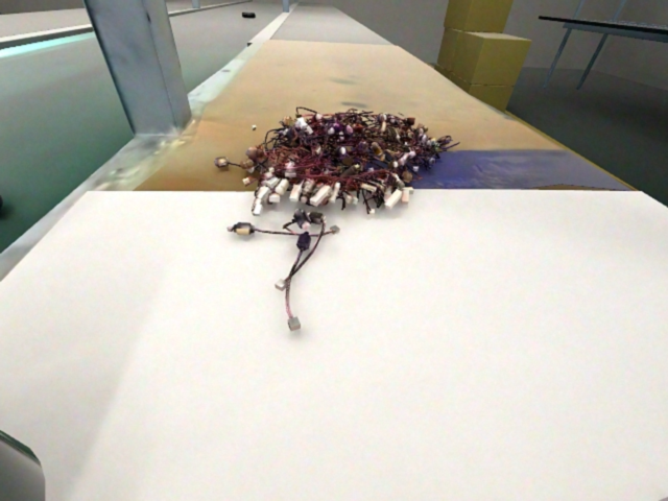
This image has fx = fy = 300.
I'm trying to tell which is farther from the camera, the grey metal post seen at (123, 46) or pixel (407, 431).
The grey metal post seen at (123, 46)
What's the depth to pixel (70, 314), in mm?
121 millimeters
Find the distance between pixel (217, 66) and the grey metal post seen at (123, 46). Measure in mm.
427 millimeters
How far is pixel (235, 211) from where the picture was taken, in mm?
182 millimeters
